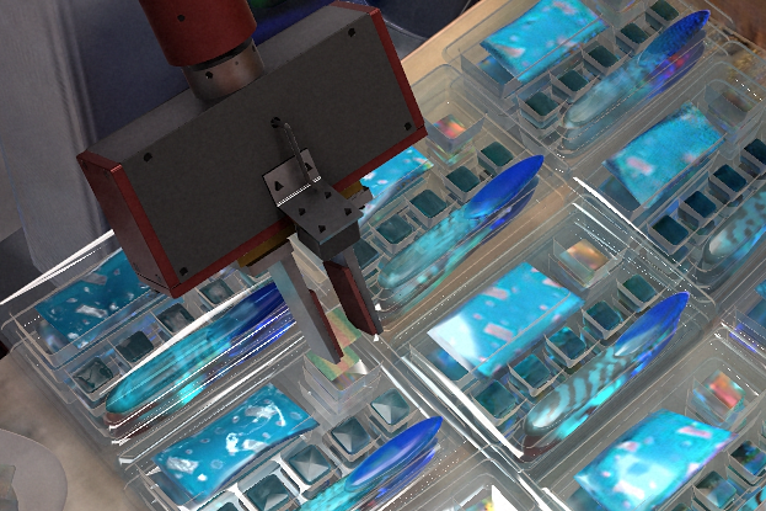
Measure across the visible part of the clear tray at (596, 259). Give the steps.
True span ~ 10.7 cm
Edges: (497, 255), (615, 398)
Span in pixels = sqrt((615 - 497)**2 + (398 - 255)**2) = 185 px
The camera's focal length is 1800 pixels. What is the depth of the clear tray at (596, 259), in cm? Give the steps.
Depth = focal length * true span / span in pixels = 1800 * 10.7 / 185 = 104.1 cm
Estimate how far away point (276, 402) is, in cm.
95.2
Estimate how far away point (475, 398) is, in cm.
96.5
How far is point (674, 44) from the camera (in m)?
1.092
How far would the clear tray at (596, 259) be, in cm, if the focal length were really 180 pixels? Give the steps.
Depth = focal length * true span / span in pixels = 180 * 10.7 / 185 = 10.4 cm
